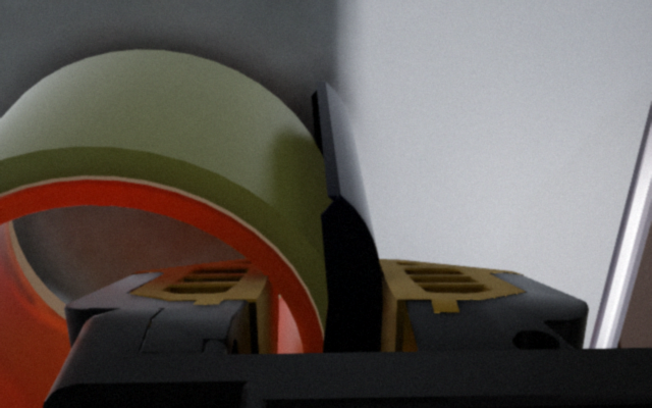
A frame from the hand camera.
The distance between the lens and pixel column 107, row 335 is 9.1 centimeters.
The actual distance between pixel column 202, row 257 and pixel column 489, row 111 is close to 8.8 centimeters.
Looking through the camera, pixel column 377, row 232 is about 21.1 centimeters away.
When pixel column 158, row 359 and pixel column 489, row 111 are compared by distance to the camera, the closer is pixel column 158, row 359.
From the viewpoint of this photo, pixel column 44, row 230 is 20.7 centimeters away.
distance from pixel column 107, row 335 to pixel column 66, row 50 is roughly 11.5 centimeters
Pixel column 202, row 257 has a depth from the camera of 21.3 centimeters.
